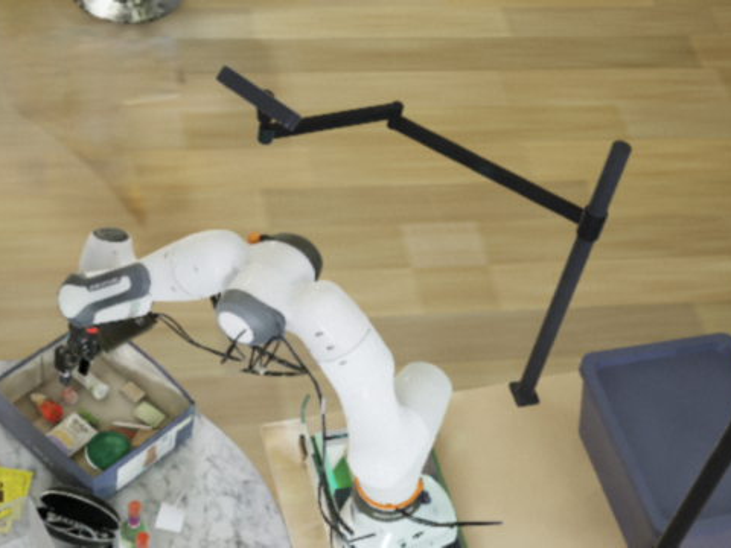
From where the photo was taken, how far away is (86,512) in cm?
266.7

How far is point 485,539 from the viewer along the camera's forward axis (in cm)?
269.3

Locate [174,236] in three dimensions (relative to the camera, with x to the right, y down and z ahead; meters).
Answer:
(-0.572, -0.112, 4.147)

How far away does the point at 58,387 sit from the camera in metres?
2.862

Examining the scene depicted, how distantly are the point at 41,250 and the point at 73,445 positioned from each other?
1.402 meters

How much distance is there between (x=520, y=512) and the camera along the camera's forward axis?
8.999 ft

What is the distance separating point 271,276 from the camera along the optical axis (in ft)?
7.430

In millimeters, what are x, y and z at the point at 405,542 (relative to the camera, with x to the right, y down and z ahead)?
(74, 496, 2569)

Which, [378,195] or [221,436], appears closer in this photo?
[221,436]

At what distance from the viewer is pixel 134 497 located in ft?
8.931

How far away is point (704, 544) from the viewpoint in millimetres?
2610

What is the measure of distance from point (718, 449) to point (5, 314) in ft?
7.592

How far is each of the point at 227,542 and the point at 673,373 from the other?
0.942 meters

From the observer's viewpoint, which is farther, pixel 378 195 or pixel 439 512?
pixel 378 195

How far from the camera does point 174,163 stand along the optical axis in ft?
14.261

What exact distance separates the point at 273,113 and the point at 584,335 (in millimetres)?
1954

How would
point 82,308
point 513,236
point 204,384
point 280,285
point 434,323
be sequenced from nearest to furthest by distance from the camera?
1. point 280,285
2. point 82,308
3. point 204,384
4. point 434,323
5. point 513,236
